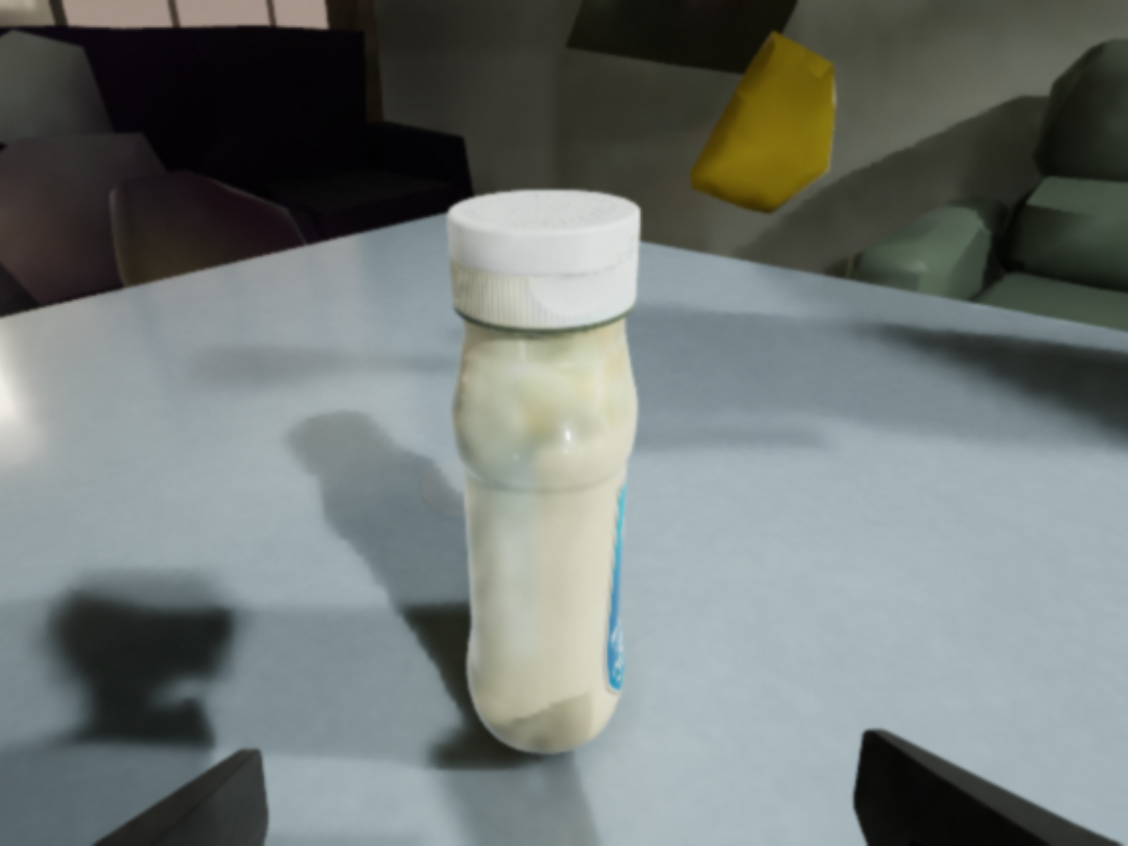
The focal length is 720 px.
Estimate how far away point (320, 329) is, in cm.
47.6
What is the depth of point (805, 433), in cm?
34.2
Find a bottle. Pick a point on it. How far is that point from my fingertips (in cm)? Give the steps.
Where the fingertips would meet: at (561, 772), depth ≈ 10.9 cm
Bottle: at (535, 512), depth ≈ 15.7 cm
Ahead = object depth − fingertip depth = 15.7 − 10.9 = 4.8 cm
Right of the fingertips ≈ -0.3 cm
Down from the fingertips ≈ -3.3 cm
Straight-line distance = √(ahead² + right² + down²) = √(4.8² + (-0.3)² + (-3.3)²) = 5.8 cm
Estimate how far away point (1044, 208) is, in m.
1.612
